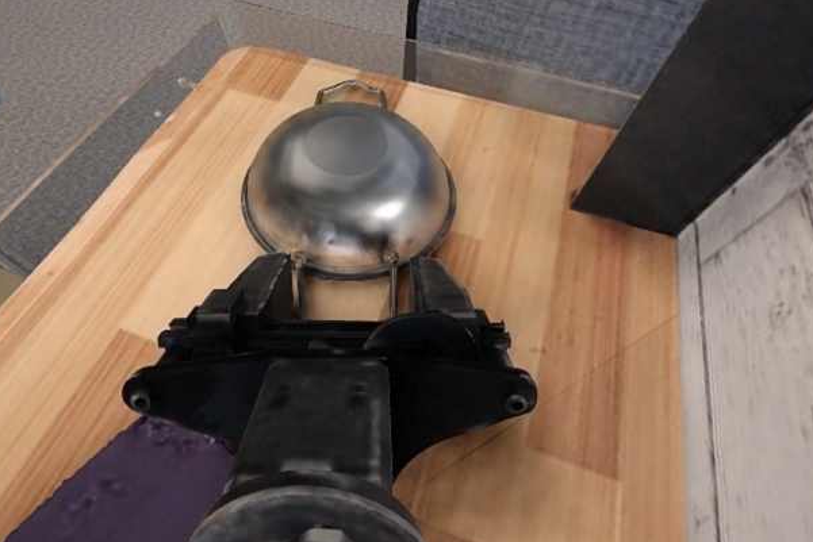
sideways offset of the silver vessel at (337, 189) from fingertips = left: 0.4 centimetres
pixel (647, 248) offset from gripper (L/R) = right: 12.7 centimetres
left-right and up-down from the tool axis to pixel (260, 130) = left: 4.9 centimetres and up: 4.7 centimetres
